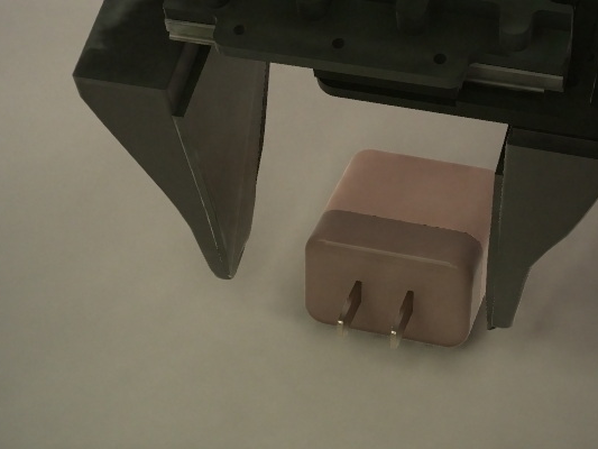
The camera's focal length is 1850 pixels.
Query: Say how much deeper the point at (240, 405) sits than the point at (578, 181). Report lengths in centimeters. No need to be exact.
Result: 6cm
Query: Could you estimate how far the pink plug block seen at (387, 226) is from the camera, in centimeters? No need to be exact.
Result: 44cm
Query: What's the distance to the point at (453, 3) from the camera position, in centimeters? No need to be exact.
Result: 35cm
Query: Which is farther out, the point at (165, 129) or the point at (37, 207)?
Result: the point at (37, 207)
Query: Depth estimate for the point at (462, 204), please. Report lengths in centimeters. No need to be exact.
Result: 45cm
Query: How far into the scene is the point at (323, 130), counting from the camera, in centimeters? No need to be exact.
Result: 53cm
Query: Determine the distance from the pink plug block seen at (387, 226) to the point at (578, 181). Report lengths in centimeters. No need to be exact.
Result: 8cm
